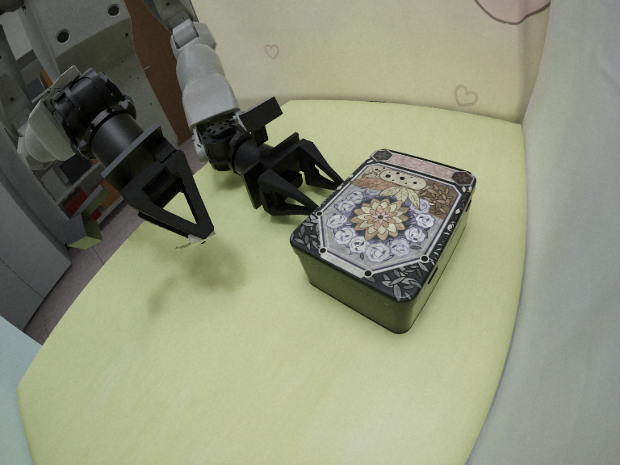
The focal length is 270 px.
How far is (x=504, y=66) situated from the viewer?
35.1cm

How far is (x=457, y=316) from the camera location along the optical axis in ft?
0.733

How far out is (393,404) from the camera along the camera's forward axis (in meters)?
0.188

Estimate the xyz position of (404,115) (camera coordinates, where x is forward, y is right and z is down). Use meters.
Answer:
(0.508, 0.194, -0.242)

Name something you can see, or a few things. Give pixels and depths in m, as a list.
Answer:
- printed metal box [392, 245]: 0.214 m

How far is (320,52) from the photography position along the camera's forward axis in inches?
22.16

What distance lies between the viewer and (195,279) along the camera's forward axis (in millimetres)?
337

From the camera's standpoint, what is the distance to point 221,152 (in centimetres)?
39.8

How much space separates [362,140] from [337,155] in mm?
59

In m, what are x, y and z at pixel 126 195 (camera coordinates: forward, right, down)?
(0.195, -0.156, -0.031)

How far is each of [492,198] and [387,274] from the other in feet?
0.742

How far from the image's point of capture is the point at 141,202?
0.202 meters

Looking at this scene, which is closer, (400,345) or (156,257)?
(400,345)

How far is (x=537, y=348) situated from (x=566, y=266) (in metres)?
0.064

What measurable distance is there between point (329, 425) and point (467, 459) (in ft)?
0.398

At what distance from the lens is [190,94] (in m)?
0.413

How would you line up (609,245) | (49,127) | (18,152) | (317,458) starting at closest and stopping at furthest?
1. (609,245)
2. (317,458)
3. (49,127)
4. (18,152)
